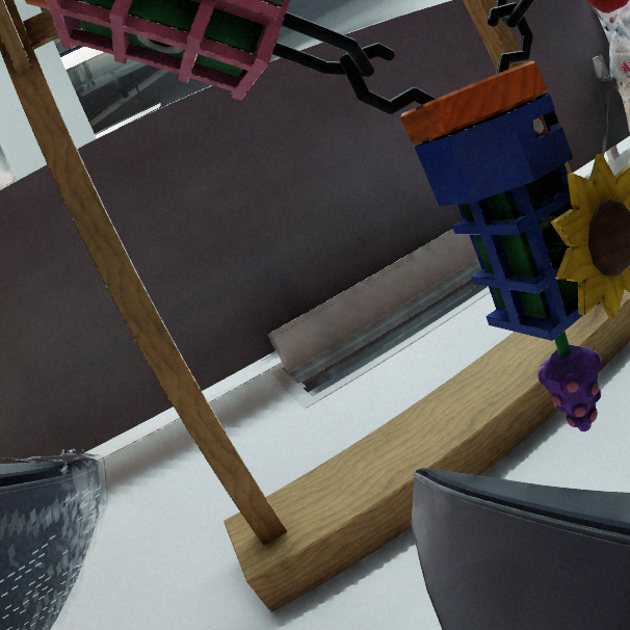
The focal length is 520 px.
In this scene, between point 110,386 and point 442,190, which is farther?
point 110,386

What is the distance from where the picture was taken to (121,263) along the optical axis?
9.09 inches

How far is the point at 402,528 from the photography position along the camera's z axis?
0.278m

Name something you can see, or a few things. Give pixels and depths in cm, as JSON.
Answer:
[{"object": "hooked cap", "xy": [436, 122], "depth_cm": 15.4}, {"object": "sunflower", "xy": [607, 213], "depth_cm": 13.8}, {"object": "wooden stand", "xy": [484, 395], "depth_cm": 31.6}, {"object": "blue slatted container", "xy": [466, 171], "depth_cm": 15.6}]

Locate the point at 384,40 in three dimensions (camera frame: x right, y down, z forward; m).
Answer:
(0.095, -0.361, 0.611)

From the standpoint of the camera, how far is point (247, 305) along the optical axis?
608 mm

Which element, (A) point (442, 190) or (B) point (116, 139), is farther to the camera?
(B) point (116, 139)

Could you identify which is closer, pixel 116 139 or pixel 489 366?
pixel 489 366

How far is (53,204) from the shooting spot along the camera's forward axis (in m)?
0.518

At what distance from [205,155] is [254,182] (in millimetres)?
66

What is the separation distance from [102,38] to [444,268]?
1.851ft

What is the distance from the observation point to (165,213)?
0.561 metres

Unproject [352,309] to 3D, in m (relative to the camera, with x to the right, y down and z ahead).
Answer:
(0.045, -0.007, 0.616)

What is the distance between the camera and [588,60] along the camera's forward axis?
28.80 inches

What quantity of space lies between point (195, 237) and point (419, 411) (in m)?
0.351

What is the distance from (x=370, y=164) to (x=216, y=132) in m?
0.198

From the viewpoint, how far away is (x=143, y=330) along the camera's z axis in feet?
0.782

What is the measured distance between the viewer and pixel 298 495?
0.309 m
